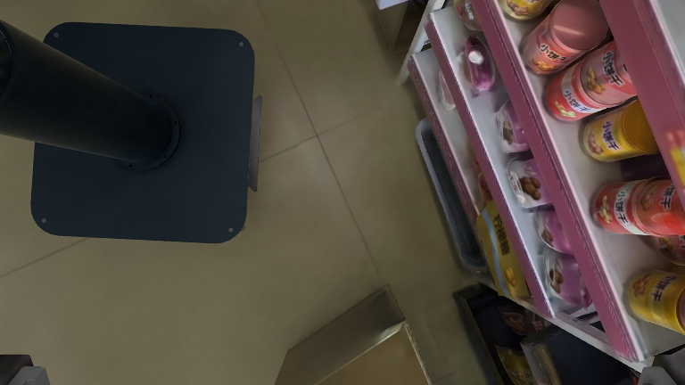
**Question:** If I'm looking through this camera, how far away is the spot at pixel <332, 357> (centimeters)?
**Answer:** 105.3 centimeters

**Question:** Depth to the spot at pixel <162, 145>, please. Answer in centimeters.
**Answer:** 113.1 centimeters

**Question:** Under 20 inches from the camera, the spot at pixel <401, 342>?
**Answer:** No

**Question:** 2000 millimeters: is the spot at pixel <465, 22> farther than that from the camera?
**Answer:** No

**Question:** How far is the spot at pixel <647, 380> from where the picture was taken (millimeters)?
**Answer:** 66 millimeters

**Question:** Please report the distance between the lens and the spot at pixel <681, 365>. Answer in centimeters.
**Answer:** 6.5 centimeters

